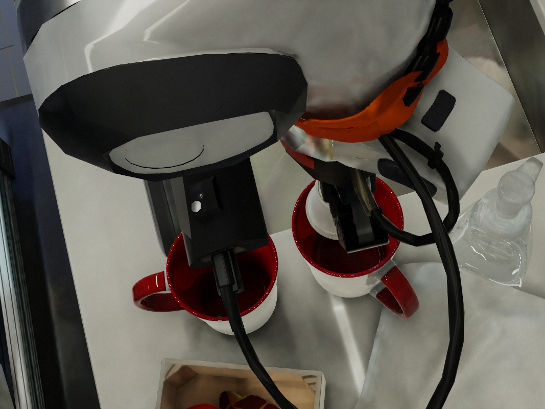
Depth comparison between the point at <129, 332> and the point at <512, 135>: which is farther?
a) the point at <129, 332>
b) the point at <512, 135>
b) the point at <512, 135>
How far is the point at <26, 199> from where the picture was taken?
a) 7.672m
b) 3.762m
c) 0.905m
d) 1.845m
c) 0.905m
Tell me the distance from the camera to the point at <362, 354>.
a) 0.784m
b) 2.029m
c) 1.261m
a) 0.784m
